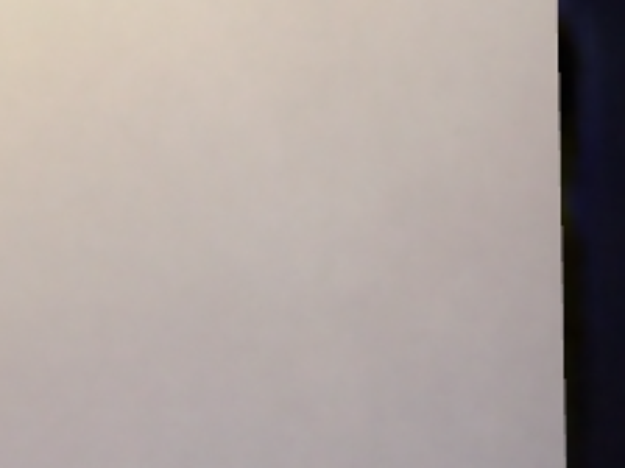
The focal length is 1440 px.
### How far away does the spot at [578, 419] sit from the point where this was shot, in m?
0.072 m

### Where along the depth axis is the spot at [609, 291], counting from the camera, in m?
0.070 m

### Report the depth value at the spot at [604, 285]. In m, please.
0.070 m

